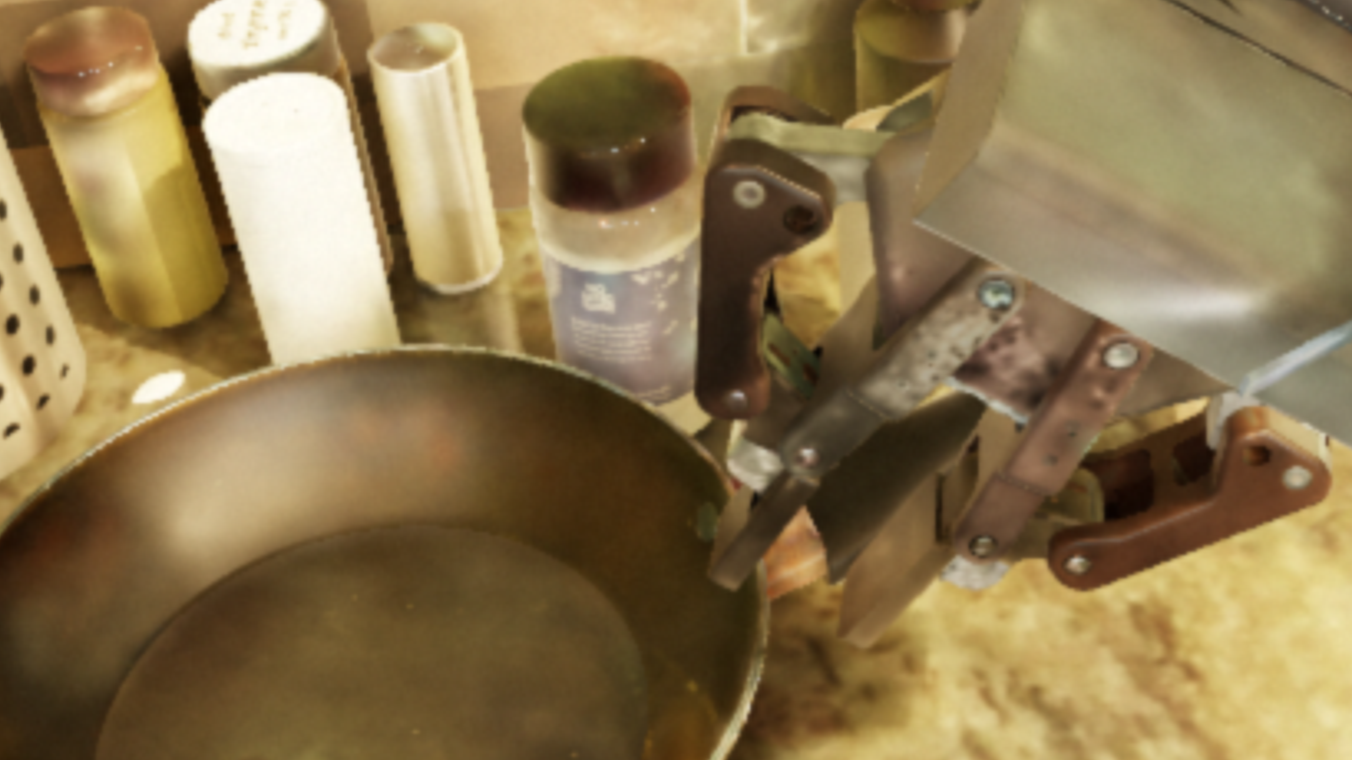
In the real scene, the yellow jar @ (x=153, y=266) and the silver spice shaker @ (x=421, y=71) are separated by 0.106 metres, point to point.
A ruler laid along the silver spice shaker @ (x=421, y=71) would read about 0.083 metres.
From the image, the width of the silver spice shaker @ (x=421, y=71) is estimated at 0.027 metres.
